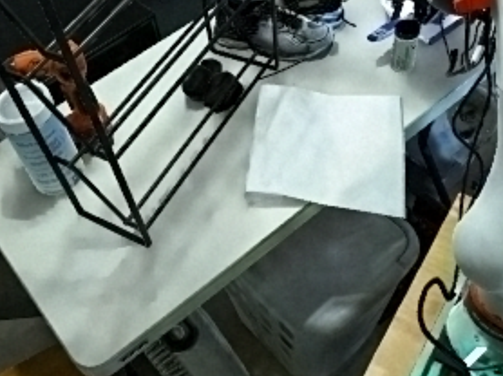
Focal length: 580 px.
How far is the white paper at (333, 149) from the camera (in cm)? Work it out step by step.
Physical size: about 29.4 cm
Endpoints: (251, 140), (405, 157)
Size in the image = sqrt((405 - 251)^2 + (157 - 140)^2) = 155 px
Distance = focal length * physical size / size in the image = 580 * 29.4 / 155 = 110.0 cm
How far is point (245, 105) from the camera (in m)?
1.253
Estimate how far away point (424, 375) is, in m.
0.964
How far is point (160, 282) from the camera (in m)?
1.026
